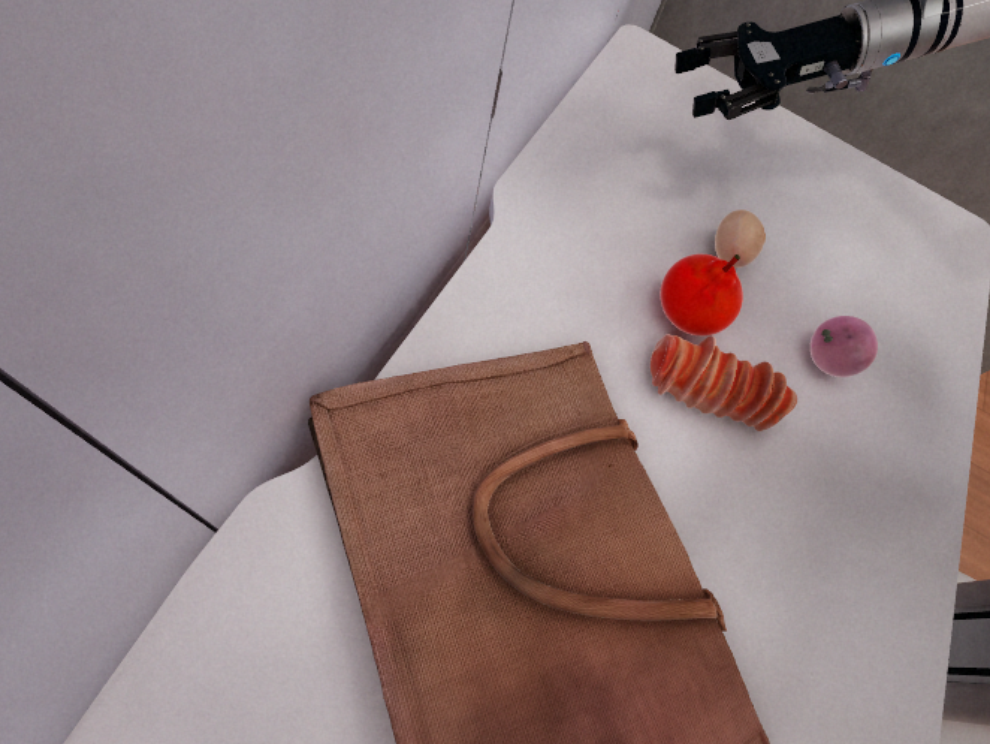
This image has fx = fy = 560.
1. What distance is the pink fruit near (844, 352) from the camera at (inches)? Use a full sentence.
The pink fruit near (844, 352) sits 21.9 inches from the camera.
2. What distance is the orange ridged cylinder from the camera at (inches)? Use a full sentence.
The orange ridged cylinder sits 20.8 inches from the camera.
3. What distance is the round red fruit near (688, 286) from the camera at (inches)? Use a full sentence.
The round red fruit near (688, 286) sits 21.2 inches from the camera.
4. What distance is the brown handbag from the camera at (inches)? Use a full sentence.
The brown handbag sits 17.3 inches from the camera.
